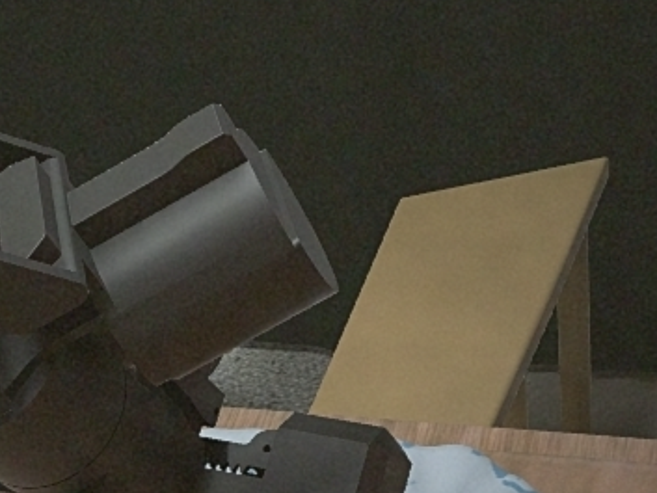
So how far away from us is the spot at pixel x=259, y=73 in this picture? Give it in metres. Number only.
2.10
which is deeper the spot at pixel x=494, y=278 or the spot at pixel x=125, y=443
spot at pixel x=494, y=278
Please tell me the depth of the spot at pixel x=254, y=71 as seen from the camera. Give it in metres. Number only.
2.10
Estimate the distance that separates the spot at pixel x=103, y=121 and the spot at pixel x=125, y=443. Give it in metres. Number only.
1.65
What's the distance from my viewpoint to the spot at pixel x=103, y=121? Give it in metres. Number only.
2.18
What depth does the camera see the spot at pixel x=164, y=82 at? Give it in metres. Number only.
2.14
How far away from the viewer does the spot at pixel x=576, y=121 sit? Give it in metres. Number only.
2.03
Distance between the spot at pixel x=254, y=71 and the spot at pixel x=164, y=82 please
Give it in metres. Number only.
0.11
